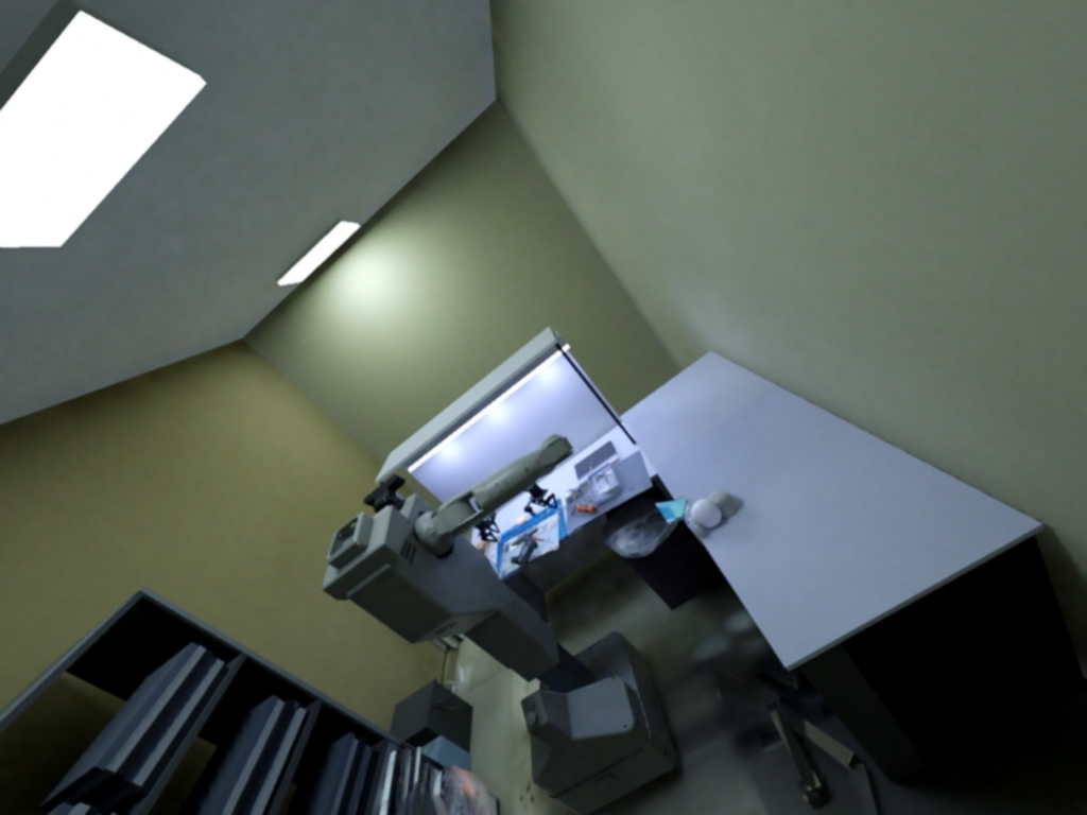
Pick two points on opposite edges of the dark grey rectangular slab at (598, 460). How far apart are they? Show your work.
True span ≈ 26.3 cm
Edge pixels: (576, 476), (615, 449)
Span in pixels = √((615 − 576)² + (476 − 449)²) = 47 px
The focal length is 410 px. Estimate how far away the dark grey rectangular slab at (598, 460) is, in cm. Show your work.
Depth = focal length × true span ÷ span in pixels = 410 × 26.3 ÷ 47 = 229.4 cm
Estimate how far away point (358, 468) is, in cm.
355.6
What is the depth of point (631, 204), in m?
1.89
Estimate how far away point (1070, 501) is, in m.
0.80
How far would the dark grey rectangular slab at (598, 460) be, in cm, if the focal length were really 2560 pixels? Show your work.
Depth = focal length × true span ÷ span in pixels = 2560 × 26.3 ÷ 47 = 1432.5 cm
